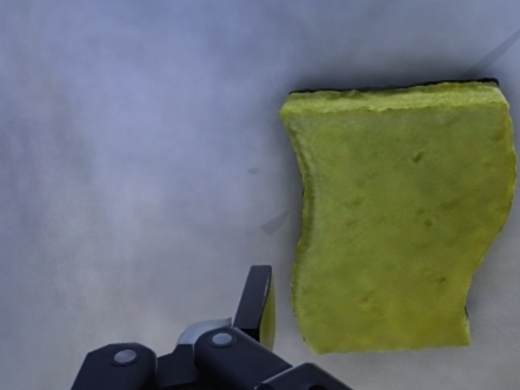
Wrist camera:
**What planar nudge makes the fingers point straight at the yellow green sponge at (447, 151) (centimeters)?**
right by 1.2 cm and up by 3.7 cm

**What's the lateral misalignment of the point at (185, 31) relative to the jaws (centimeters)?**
left by 7.0 cm

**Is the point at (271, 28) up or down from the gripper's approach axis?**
up

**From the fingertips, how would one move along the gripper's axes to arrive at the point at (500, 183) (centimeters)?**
right by 3.1 cm, up by 2.5 cm and forward by 1.8 cm

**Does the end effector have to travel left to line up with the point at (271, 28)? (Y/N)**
Y

